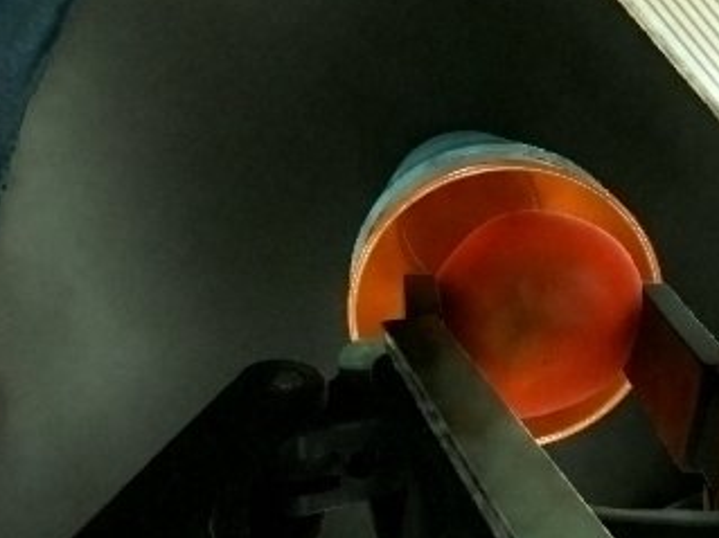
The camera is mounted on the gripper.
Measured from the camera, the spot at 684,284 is 290 millimetres away.
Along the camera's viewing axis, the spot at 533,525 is 75 millimetres out.
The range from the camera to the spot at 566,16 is 256 millimetres.
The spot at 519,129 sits 271 millimetres from the camera.
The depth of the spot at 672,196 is 278 millimetres.
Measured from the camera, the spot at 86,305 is 303 millimetres away.
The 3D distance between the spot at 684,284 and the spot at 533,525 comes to 242 millimetres.
